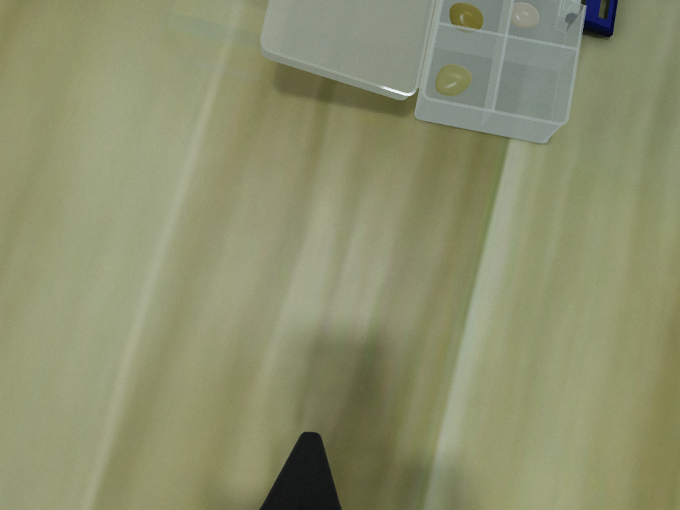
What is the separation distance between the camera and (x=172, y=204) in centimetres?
22.4

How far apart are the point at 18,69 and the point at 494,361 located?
0.257 metres

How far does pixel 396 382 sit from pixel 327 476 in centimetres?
11.4

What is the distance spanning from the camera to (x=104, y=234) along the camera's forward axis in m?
0.223

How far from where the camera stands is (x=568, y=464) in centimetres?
21.0

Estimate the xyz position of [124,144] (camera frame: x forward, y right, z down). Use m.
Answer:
(0.228, -0.099, -0.051)

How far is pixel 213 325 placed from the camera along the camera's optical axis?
8.57 inches

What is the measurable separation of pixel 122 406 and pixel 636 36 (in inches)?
11.35

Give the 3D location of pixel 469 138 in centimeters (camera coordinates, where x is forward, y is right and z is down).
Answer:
(22.7, 6.0, -5.3)

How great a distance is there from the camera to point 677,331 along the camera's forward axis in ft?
0.708

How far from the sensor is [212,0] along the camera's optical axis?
0.236 meters

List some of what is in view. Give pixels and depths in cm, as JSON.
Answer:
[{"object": "small pale pink pebble", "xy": [522, 15], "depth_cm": 22.6}, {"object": "yellow-green gemstone", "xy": [450, 80], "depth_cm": 22.1}]

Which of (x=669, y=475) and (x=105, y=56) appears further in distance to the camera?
(x=105, y=56)

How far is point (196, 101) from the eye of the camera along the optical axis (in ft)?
0.754

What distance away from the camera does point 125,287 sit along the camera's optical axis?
0.722 ft

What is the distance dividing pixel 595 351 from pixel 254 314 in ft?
0.492

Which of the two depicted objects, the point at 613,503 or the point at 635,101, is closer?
the point at 613,503
